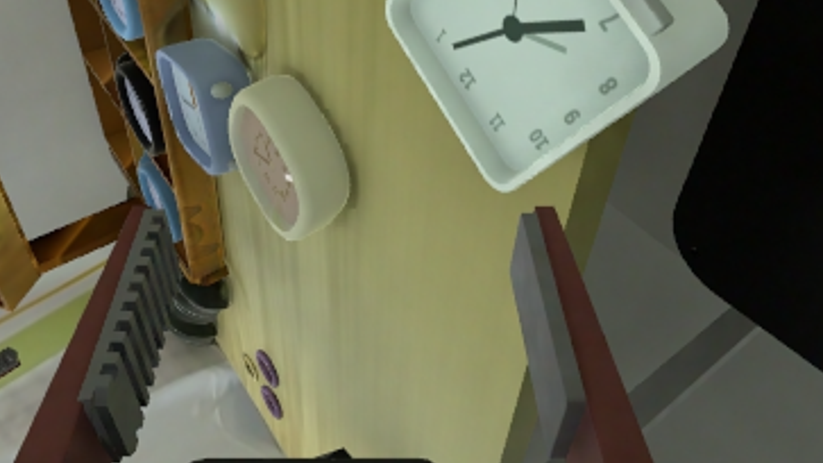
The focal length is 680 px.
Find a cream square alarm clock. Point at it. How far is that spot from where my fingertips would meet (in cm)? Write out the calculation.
Where the fingertips would meet: at (344, 241), depth ≈ 14.1 cm
Cream square alarm clock: at (268, 146), depth ≈ 39.1 cm
Ahead = object depth - fingertip depth = 39.1 - 14.1 = 25.0 cm
Right of the fingertips ≈ -5.2 cm
Down from the fingertips ≈ -1.5 cm
Straight-line distance = sqrt(ahead^2 + right^2 + down^2) = sqrt(25.0^2 + (-5.2)^2 + (-1.5)^2) = 25.6 cm
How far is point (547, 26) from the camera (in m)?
0.193
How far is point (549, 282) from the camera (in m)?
0.121
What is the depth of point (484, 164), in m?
0.230
